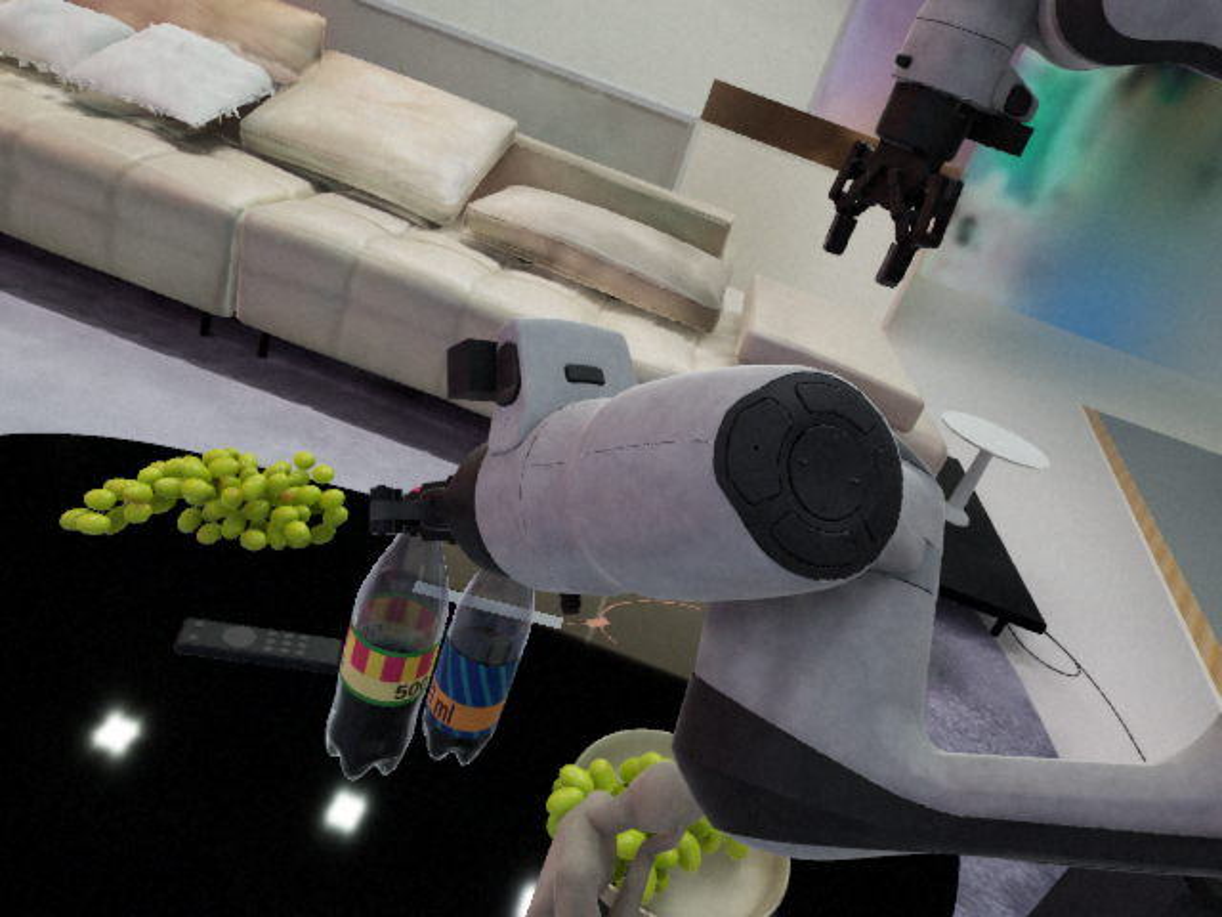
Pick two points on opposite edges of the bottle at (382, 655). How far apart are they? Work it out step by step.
True size ≈ 6.2 cm
Edge pixels: (345, 645), (433, 669)
Apparent size = √((433 - 345)² + (669 - 645)²) = 91 px
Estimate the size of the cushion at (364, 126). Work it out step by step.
True size ≈ 62.4 cm
Edge pixels: (275, 91), (484, 174)
Apparent size = √((484 - 275)² + (174 - 91)²) = 225 px
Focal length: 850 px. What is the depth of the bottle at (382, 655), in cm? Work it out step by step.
Depth = focal length · true size / apparent size = 850 · 6.2 / 91 = 57.9 cm
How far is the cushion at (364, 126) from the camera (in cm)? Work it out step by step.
Depth = focal length · true size / apparent size = 850 · 62.4 / 225 = 235.7 cm
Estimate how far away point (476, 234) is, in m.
2.25
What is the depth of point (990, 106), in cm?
72.9
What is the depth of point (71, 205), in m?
1.99
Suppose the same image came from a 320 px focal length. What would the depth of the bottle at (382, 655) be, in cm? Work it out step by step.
Depth = focal length · true size / apparent size = 320 · 6.2 / 91 = 21.8 cm
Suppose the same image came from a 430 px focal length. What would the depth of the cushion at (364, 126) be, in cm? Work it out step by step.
Depth = focal length · true size / apparent size = 430 · 62.4 / 225 = 119.3 cm
